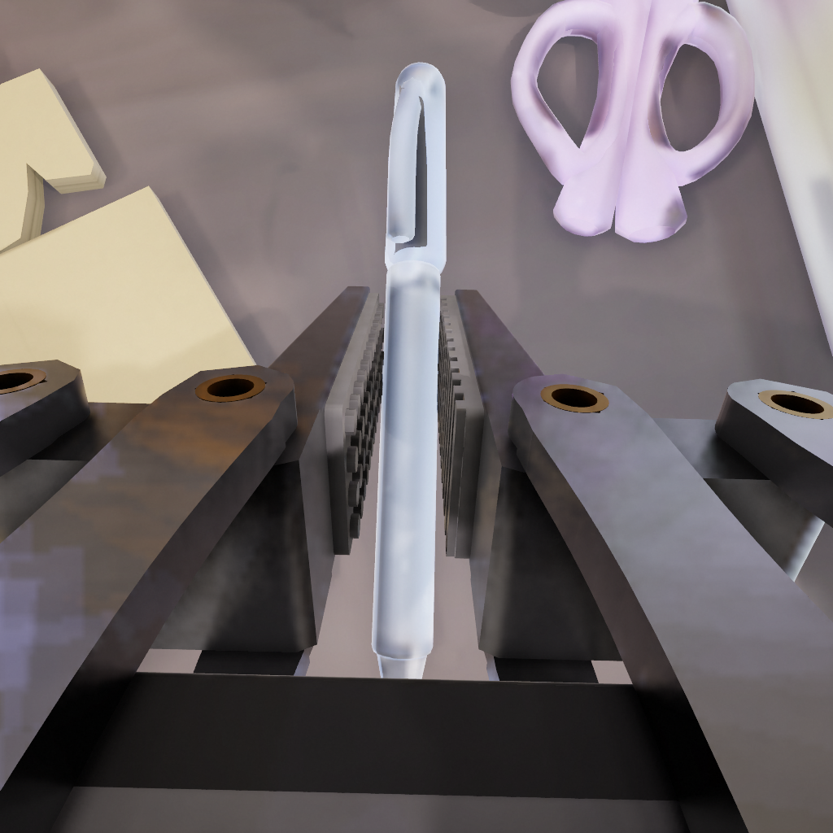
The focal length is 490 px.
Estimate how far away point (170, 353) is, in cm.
13.9
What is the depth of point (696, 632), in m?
0.022
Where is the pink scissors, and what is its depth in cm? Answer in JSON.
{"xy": [628, 178], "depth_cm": 14.6}
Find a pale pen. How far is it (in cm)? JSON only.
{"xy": [416, 408], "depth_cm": 10.0}
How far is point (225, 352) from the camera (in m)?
0.140
